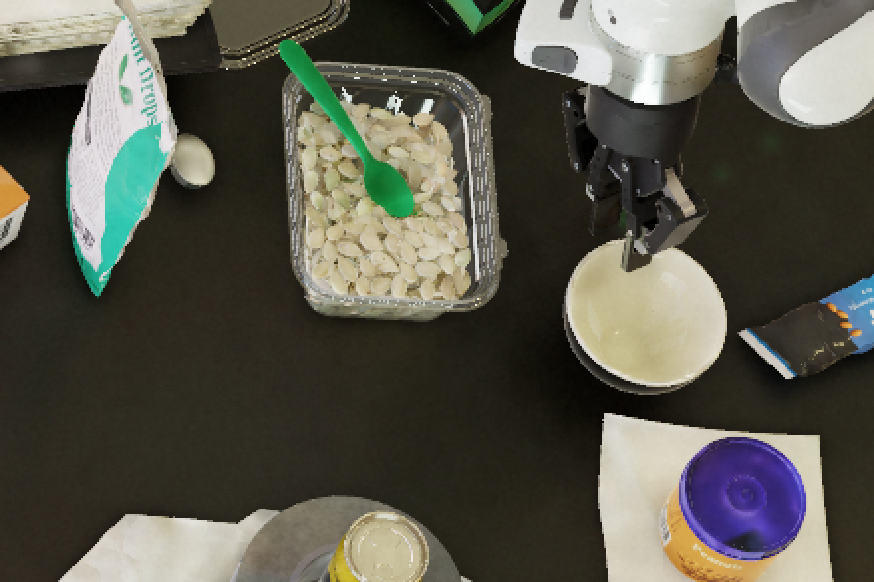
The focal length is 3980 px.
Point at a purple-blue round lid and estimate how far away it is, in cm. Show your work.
Pixel: (749, 473)
Edge pixels: (679, 498), (806, 498)
Span in the image = 806 − 679 = 127 px
Actual span ≈ 8.8 cm
Distance from the camera = focal length × actual span ÷ span in the image = 3980 × 8.8 ÷ 127 = 275.8 cm
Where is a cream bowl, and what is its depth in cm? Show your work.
Pixel: (630, 314)
Edge pixels: (564, 304), (724, 334)
Span in the image = √((724 − 564)² + (334 − 304)²) = 163 px
Actual span ≈ 11.5 cm
Distance from the camera = focal length × actual span ÷ span in the image = 3980 × 11.5 ÷ 163 = 280.8 cm
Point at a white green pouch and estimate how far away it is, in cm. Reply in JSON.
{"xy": [130, 120], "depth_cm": 259.4}
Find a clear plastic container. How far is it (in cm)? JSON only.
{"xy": [461, 122], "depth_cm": 278.3}
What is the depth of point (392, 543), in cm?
251.0
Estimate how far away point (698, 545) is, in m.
2.670
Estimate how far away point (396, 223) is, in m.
2.731
